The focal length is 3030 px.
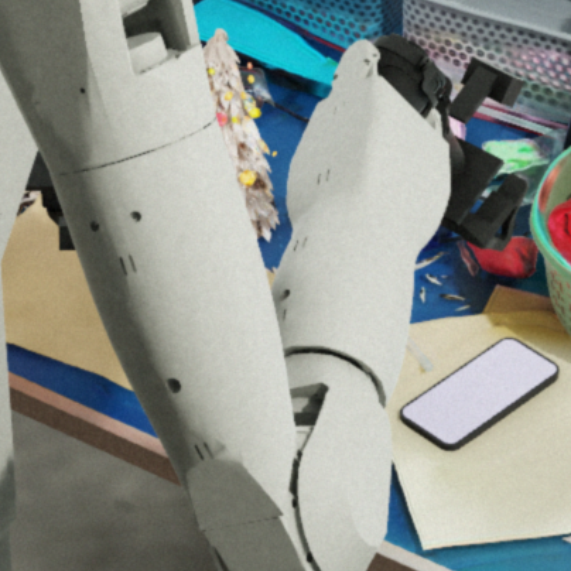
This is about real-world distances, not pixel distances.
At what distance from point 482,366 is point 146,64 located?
2.651 ft

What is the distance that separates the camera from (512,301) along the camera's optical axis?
274.1 centimetres

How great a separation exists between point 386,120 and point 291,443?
1.153 feet

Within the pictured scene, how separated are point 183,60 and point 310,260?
10.88 inches

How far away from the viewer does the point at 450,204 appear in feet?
7.976

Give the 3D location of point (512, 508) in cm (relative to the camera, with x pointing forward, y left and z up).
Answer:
(253.4, -19.0, -18.6)

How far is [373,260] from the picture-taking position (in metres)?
2.163

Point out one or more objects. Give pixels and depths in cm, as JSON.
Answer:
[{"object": "small tan sheet", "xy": [515, 301], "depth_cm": 274.1}, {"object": "phone", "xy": [516, 379], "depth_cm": 264.6}, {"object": "tan paper sheet", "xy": [568, 472], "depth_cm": 256.9}]

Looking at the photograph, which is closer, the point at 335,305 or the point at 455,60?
the point at 335,305

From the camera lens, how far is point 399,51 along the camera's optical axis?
7.636 ft

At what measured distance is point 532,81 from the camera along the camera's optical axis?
9.620 ft

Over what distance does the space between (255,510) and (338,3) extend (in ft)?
3.619

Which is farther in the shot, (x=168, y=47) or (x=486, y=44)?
(x=486, y=44)

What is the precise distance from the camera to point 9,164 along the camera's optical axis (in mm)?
2230

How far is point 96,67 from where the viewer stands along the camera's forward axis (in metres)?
1.889

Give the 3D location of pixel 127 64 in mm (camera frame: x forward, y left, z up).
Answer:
(1892, 98, 138)

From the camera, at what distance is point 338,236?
217.4 centimetres

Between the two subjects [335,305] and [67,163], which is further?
[335,305]
